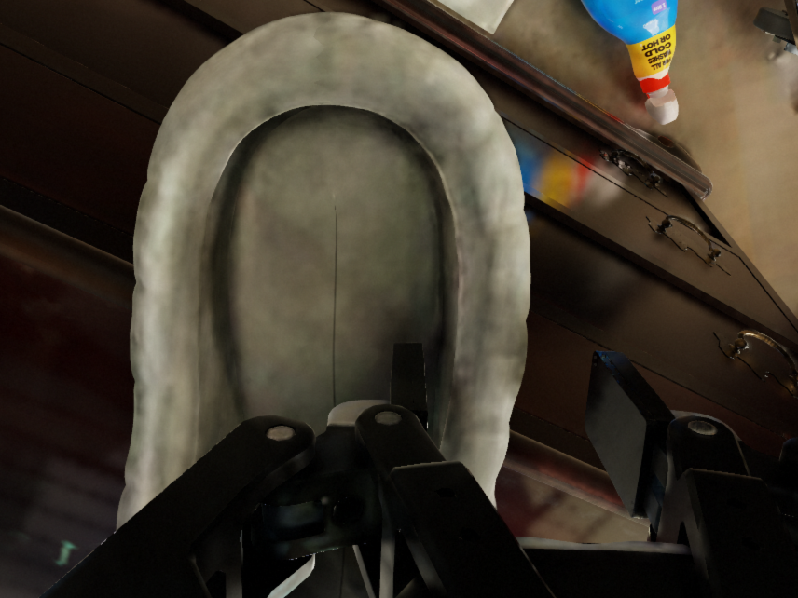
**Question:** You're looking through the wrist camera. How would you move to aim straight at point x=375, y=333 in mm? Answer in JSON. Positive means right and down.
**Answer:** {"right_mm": -31, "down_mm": -11}

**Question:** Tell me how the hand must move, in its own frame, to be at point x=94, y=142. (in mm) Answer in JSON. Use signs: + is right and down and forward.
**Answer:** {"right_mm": -141, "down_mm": -48, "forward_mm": 116}

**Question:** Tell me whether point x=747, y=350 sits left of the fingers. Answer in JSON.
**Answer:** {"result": false}

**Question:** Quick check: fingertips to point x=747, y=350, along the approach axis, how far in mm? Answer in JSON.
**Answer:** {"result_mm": 319}

